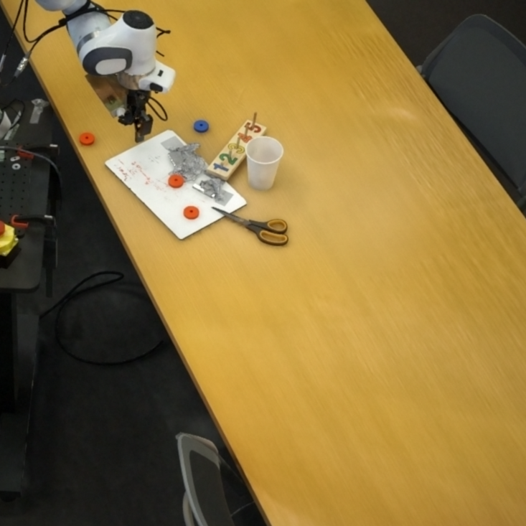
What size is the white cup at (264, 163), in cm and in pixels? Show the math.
Real size: about 13.0 cm
Edges: (264, 136), (264, 190)
Apparent size = 190 - 136 = 54 px
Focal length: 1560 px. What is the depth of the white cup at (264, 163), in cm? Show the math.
Depth = focal length * real size / apparent size = 1560 * 13.0 / 54 = 375.6 cm
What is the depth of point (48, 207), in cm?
497.6
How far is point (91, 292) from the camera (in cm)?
475.9
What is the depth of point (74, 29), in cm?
347.9
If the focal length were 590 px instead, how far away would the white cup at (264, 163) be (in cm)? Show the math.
Depth = focal length * real size / apparent size = 590 * 13.0 / 54 = 142.0 cm
